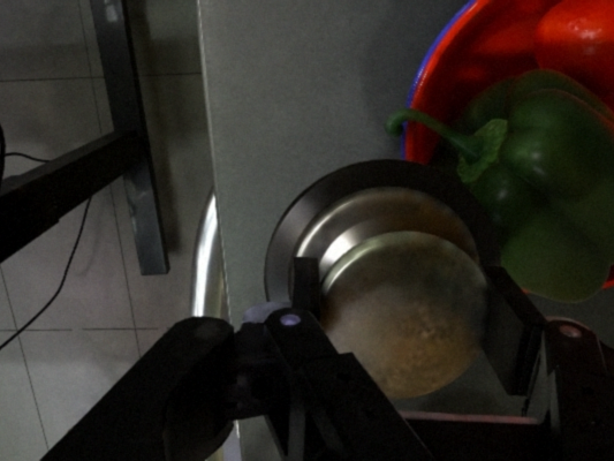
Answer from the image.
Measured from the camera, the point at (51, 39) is 108.1 cm away.
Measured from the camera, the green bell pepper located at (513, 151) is 18.3 cm away.
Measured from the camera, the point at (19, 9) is 106.3 cm away.
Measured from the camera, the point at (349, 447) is 7.8 cm away.
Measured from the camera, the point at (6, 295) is 129.4 cm away.
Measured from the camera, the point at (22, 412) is 141.7 cm away.
